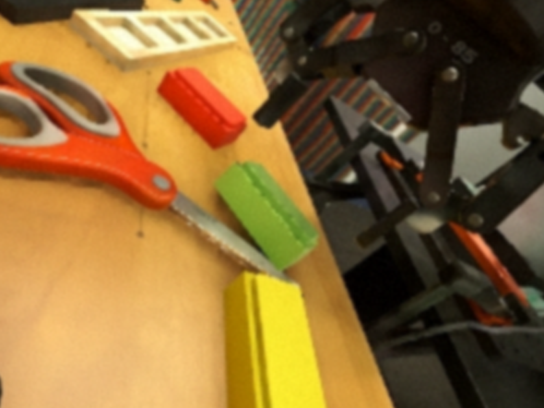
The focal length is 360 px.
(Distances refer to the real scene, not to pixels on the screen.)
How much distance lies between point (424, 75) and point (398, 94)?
0.58 inches

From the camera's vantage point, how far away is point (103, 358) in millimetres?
129

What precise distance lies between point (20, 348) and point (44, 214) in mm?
52

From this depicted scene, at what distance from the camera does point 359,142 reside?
1.618ft

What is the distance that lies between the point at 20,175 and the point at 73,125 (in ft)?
0.120

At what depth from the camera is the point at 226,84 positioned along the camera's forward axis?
0.342 meters

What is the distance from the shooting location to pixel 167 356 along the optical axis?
145 mm

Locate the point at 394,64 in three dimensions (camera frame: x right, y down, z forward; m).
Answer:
(0.060, -0.073, 0.180)

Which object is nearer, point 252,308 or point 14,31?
point 252,308

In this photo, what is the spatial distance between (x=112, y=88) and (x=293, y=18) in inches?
4.90

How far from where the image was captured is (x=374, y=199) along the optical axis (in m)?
0.453

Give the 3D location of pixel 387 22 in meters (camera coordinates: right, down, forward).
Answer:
(0.058, -0.095, 0.179)

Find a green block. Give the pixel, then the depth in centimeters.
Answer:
(263, 197), 20.4 centimeters

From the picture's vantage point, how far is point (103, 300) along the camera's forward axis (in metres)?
0.141

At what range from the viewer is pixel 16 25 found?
199 millimetres

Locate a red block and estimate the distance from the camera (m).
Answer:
(217, 129), 0.246 m

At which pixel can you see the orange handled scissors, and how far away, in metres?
[51,127], 0.156 metres

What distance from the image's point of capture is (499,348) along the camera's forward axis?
0.347m
